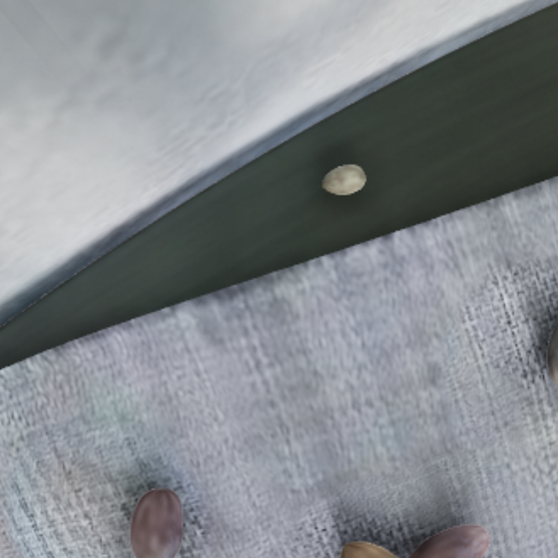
### In this photo, does the spot at x=514, y=58 lie less than 5 cm from the point the shot was taken from?
no

### In this picture, how far from the camera is the spot at x=194, y=262?
approximately 10.6 cm

### For this image, determine the depth of the spot at x=545, y=212.
approximately 11.0 cm

### How far is the spot at x=112, y=455 located from the spot at x=404, y=373?
approximately 6.0 cm

### Estimate how far the spot at x=545, y=212 lies from the spot at x=194, y=262 in the physical scene.
approximately 7.4 cm

